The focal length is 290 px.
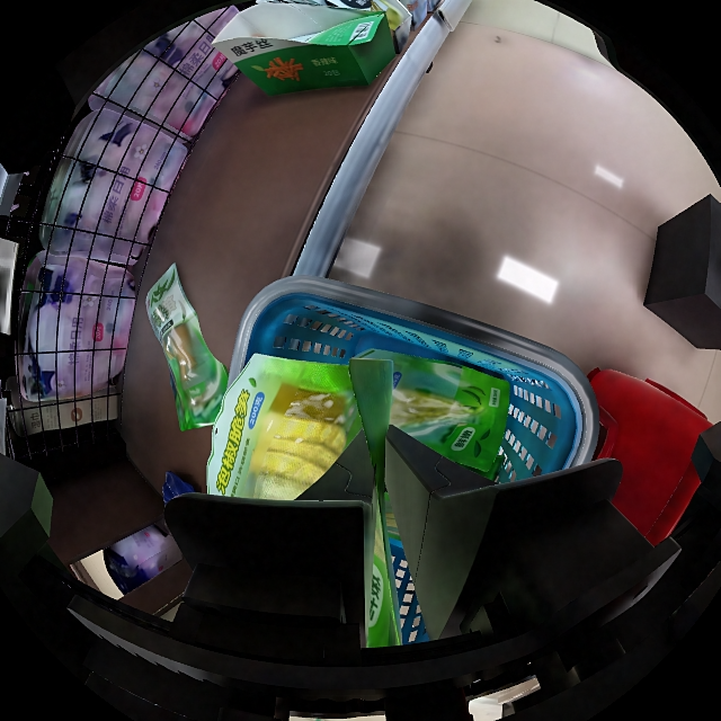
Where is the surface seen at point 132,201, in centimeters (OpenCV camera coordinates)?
(-35.1, -24.5, 30.7)

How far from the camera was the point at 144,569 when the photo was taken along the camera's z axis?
0.337 meters

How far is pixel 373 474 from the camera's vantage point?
0.209ft

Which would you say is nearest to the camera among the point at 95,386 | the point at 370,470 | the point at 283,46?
the point at 370,470

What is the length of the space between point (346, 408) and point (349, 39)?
1.183 feet

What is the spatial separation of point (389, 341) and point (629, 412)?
0.315m

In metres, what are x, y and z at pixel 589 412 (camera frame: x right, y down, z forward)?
(0.150, 0.034, 0.149)

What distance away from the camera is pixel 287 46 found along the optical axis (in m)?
0.180

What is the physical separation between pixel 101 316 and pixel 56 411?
199mm

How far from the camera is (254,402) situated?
0.186 m

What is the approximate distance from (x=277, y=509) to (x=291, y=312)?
0.228 meters

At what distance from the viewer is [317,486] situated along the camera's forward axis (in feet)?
0.191

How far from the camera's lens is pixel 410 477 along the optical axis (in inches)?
2.61

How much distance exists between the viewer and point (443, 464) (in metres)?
0.066

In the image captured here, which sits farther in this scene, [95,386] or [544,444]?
[95,386]

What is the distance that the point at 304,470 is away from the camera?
14.5cm

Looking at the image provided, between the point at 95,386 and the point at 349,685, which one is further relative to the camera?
the point at 95,386

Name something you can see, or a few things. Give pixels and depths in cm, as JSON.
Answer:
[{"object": "bamboo packet", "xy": [202, 400], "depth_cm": 31.8}, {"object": "lilac pack", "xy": [72, 197], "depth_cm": 21.5}, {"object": "blue plastic basket", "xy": [276, 303], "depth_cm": 21.9}]
